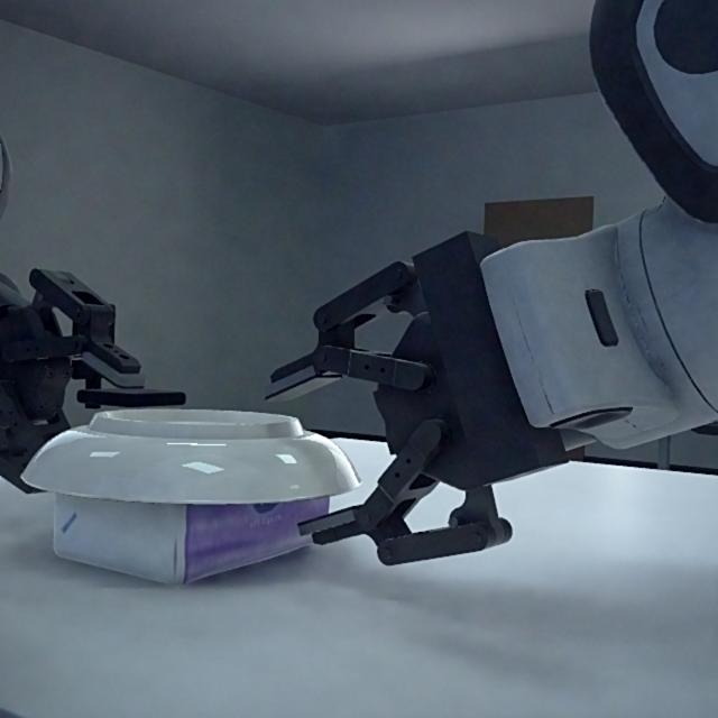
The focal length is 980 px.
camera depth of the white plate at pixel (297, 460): 19.2 in
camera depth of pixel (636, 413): 14.1 in
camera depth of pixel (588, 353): 13.3 in
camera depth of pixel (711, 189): 12.9 in
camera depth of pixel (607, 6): 13.6 in
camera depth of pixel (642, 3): 13.0 in
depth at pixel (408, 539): 17.6 in
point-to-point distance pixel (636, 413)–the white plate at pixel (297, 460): 7.4 in
